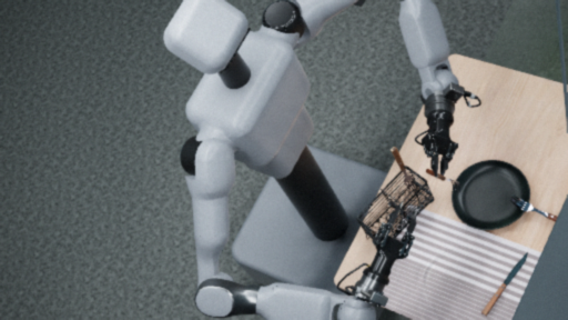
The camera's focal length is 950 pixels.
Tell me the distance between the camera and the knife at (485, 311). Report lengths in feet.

8.1 feet

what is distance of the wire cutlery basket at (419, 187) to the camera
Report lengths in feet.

8.7 feet

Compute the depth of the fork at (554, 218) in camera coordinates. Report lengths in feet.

8.2 feet

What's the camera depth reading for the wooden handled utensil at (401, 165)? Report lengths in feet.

8.4 feet

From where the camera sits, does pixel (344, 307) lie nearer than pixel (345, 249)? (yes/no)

Yes

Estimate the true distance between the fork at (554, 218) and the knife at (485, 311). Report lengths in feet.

1.0 feet

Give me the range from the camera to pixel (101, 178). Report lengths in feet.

12.5 feet

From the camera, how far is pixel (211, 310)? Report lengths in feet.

7.7 feet

